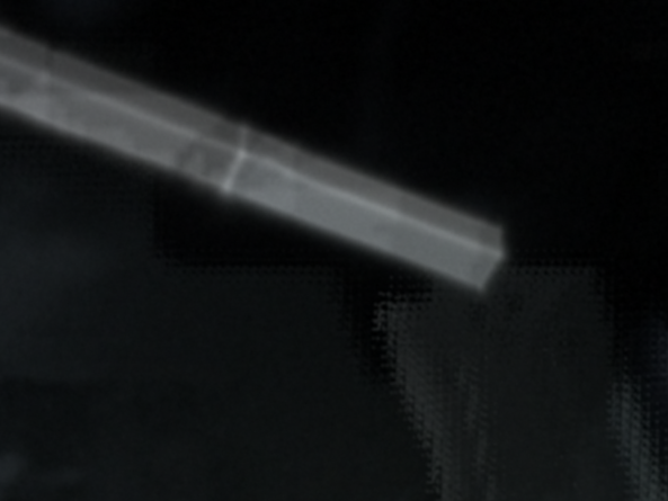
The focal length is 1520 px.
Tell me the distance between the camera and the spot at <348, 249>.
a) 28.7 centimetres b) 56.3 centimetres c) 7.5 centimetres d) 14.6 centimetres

c

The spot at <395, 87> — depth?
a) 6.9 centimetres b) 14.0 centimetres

a

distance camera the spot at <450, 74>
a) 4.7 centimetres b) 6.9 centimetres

b

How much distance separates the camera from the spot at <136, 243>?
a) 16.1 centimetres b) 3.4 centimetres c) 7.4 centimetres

c

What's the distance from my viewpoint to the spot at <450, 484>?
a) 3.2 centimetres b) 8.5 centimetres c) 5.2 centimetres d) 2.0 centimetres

b

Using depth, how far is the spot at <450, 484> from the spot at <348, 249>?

1.8 centimetres

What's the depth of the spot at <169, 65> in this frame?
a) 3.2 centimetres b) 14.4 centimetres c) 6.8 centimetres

c

